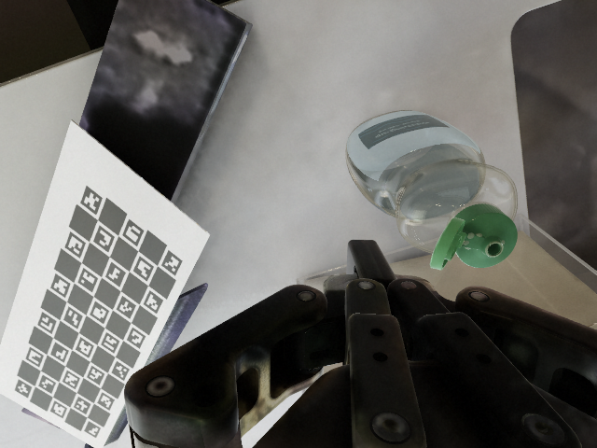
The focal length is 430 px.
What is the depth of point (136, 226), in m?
0.341
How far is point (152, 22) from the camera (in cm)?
29.6
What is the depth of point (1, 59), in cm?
115.9
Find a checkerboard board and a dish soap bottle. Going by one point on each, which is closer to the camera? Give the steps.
Checkerboard board: at (116, 309), depth ≈ 37.4 cm
Dish soap bottle: at (419, 156), depth ≈ 26.7 cm
Comparison: 26.7 < 37.4
Closer to the camera: dish soap bottle
